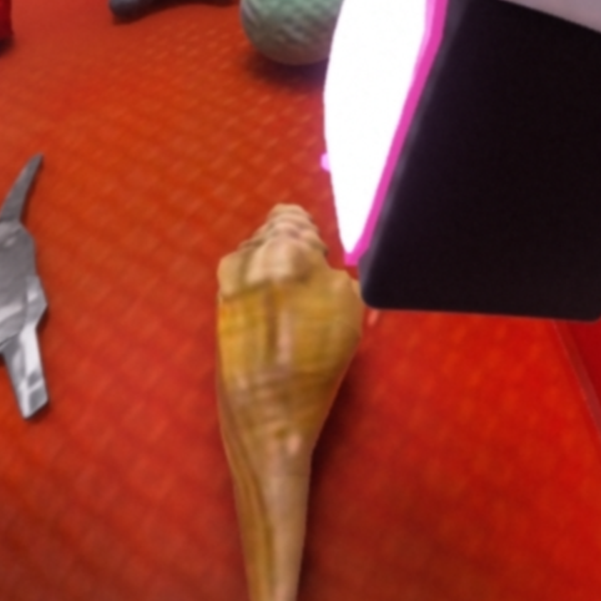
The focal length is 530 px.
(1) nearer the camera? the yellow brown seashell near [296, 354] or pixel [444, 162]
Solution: pixel [444, 162]
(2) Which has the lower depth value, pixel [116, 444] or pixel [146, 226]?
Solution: pixel [116, 444]
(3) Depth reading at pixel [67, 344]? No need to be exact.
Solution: 5 inches
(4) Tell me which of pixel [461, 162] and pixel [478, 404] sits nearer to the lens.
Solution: pixel [461, 162]
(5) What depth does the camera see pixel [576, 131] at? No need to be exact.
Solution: 1 inch
